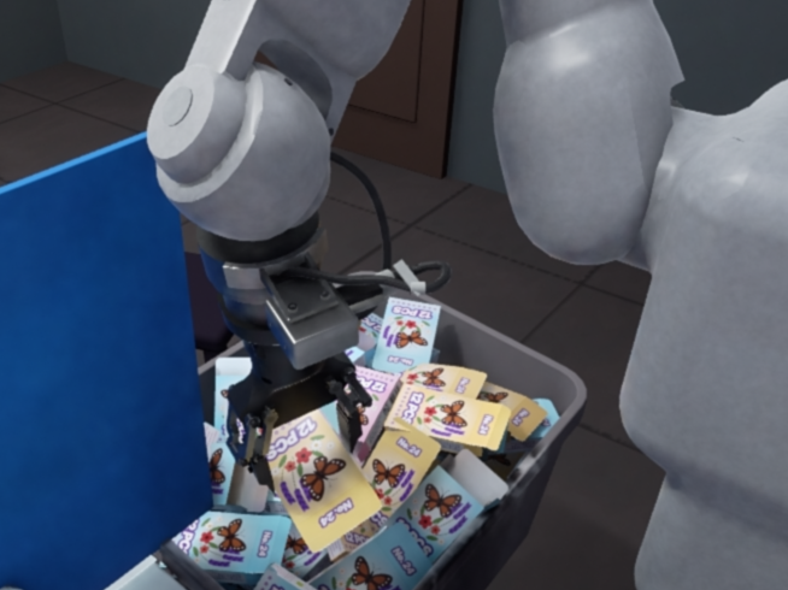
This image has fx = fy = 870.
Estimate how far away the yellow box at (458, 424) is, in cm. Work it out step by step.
True size ≈ 12.1 cm
Opposite edges: (390, 409), (503, 434)
Size in the image = √((503 − 390)² + (434 − 409)²) = 116 px
Depth = focal length × true size / size in the image = 870 × 12.1 / 116 = 90.8 cm
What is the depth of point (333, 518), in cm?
66.2
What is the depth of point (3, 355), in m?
0.581
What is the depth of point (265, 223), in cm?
47.2
